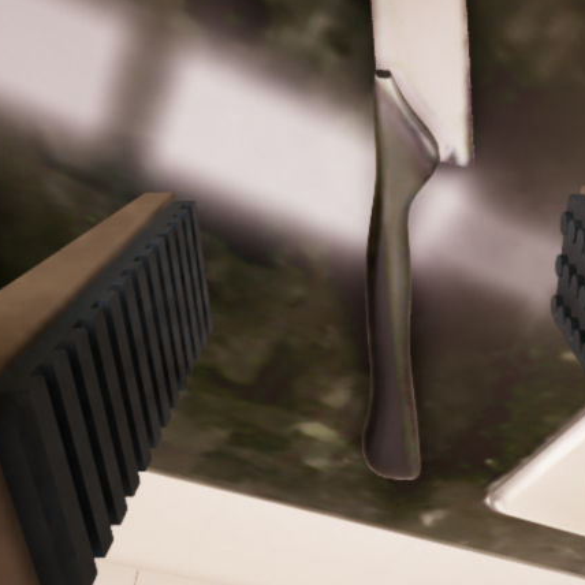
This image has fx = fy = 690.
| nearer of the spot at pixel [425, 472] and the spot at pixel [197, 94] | the spot at pixel [197, 94] |
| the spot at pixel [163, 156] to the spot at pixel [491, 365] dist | 0.107 m |
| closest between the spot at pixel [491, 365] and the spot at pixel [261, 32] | the spot at pixel [261, 32] |
